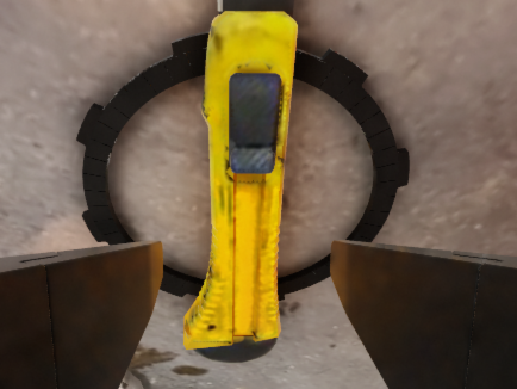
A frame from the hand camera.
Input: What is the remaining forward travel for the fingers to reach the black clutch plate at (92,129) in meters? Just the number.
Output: 0.020
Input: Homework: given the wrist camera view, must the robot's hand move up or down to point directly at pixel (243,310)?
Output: down
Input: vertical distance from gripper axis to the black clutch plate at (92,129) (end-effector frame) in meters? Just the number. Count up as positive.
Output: +0.034
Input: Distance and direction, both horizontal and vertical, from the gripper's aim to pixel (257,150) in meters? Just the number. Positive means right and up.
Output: +0.003, +0.029
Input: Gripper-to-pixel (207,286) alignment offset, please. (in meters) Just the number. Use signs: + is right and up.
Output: -0.014, -0.030
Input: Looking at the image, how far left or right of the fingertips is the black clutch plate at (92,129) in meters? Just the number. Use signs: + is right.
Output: -0.050
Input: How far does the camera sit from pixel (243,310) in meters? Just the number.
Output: 0.143
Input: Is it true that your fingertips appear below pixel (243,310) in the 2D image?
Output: no
